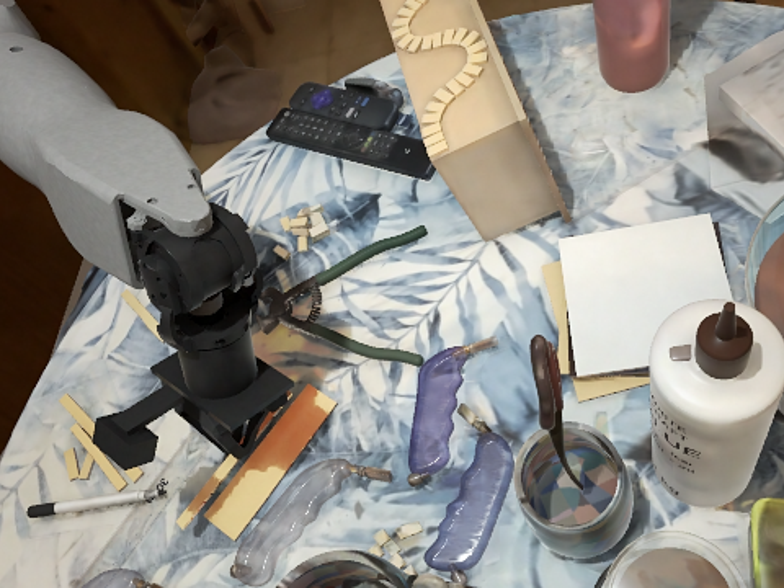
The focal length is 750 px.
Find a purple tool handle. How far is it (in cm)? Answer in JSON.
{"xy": [467, 536], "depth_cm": 62.9}
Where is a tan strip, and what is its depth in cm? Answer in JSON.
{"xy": [227, 466], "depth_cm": 68.7}
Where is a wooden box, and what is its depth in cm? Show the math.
Position in the image: (482, 97)
Edge pixels: (421, 134), (517, 93)
Span in the image = sqrt((517 - 421)^2 + (134 - 93)^2) = 104 px
True span ≈ 9.3 cm
Depth = focal length * true span / span in the image = 750 * 9.3 / 104 = 67.1 cm
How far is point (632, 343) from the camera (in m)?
0.68
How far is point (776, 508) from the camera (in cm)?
54.4
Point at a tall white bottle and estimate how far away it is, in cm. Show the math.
Position in the image: (719, 443)
Edge pixels: (650, 403), (778, 403)
Span in the image = 778 - 650 = 128 px
True span ≈ 8.2 cm
Depth = focal length * true span / span in the image = 750 * 8.2 / 128 = 48.0 cm
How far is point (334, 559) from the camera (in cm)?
52.8
